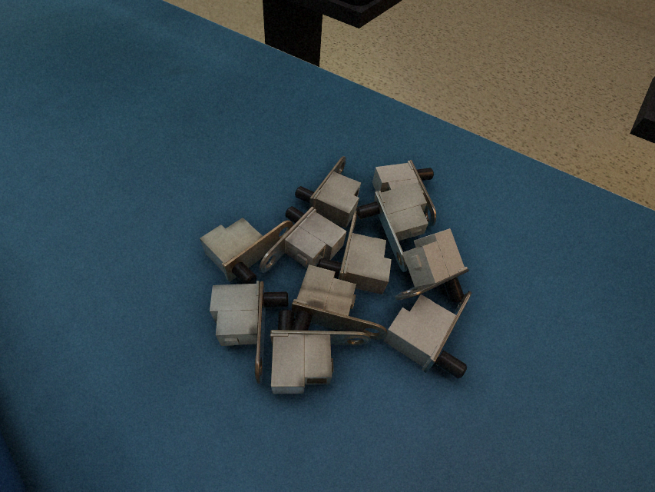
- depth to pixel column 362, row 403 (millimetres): 137
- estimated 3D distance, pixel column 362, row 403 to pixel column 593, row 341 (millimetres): 100
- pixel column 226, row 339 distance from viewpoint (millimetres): 137
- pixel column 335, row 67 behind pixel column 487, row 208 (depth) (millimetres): 1556
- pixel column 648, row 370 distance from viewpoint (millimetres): 153
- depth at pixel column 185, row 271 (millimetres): 162
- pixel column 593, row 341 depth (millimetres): 158
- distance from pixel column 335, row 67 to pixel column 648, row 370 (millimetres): 1832
